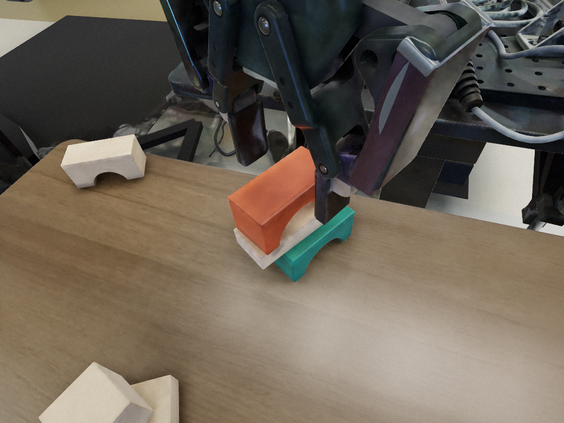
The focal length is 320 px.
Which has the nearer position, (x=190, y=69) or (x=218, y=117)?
(x=190, y=69)

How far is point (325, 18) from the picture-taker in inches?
3.72

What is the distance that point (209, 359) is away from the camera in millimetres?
199

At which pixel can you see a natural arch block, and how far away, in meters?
(85,164), 0.283 meters

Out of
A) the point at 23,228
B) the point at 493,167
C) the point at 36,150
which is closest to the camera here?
the point at 23,228

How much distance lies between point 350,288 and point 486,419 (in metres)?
0.098

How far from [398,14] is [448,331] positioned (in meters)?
0.184

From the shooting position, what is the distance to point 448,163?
99.5 cm

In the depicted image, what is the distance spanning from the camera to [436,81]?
0.085 m

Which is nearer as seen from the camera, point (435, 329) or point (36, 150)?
point (435, 329)

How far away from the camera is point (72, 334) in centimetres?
21.5

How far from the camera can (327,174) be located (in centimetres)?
13.6

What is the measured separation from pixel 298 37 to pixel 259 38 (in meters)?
0.021

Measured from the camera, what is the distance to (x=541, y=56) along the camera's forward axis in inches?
12.64

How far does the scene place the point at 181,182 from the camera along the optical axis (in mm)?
299

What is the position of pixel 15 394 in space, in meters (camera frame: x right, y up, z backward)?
(-0.160, -0.110, -0.194)

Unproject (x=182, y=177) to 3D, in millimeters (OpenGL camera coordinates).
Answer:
(-94, 32, -303)

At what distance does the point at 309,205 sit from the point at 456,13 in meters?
0.139

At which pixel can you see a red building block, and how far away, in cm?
[270, 209], 17.3 cm

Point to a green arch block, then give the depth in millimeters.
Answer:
(340,224), 220 millimeters
